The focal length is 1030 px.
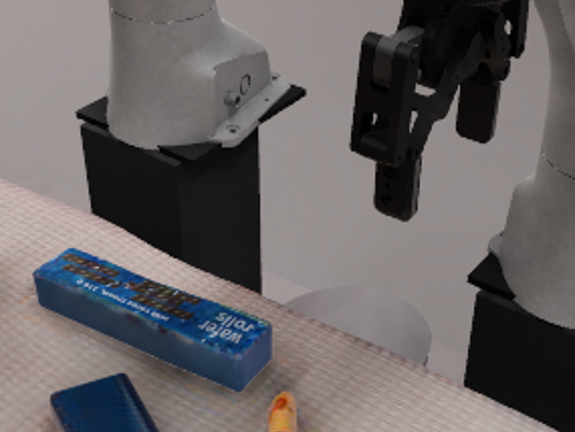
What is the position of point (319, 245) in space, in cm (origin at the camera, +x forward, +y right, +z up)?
(220.1, 6.9, -6.3)

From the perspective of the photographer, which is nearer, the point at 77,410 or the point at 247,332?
the point at 77,410

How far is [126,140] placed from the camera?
1138 mm

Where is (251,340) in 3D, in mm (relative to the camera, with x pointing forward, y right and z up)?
(819, -28, -98)

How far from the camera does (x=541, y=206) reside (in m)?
0.87

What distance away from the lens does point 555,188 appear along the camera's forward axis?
2.782 ft

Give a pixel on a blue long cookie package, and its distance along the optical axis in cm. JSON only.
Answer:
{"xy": [192, 334], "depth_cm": 82.5}

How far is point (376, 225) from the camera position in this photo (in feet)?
7.42

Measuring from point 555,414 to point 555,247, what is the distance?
0.576ft

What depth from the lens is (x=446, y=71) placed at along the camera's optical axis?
487 mm

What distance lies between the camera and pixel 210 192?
1176 millimetres

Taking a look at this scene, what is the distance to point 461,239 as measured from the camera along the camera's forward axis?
2.22 metres

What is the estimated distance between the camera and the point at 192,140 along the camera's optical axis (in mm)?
1128

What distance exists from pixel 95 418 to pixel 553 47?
1.465 feet

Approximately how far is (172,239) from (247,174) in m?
0.12

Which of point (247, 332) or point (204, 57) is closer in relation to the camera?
point (247, 332)

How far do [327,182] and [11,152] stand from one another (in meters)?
0.75

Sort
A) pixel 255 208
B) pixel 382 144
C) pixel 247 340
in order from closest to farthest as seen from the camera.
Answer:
pixel 382 144 → pixel 247 340 → pixel 255 208
